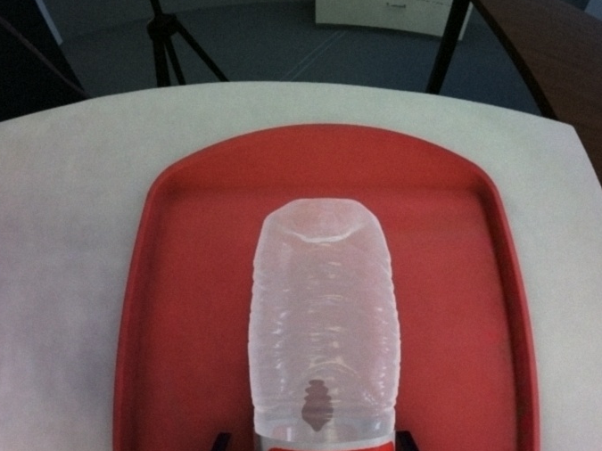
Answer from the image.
Q1. Which is the more distant of the point at (550, 256) and the clear plastic bottle seen at (328, 246)?
(A) the clear plastic bottle seen at (328, 246)
(B) the point at (550, 256)
A1. B

Q2. Let me know the depth of the point at (310, 175).
(A) 41.5 cm
(B) 22.2 cm
A2. B

Q3. Which is at less depth: the point at (479, 90) or the point at (151, 126)?
(A) the point at (479, 90)
(B) the point at (151, 126)
A3. B

Q4. Is the camera more than 11 cm away from the point at (234, 292)?
(A) No
(B) Yes
A4. B

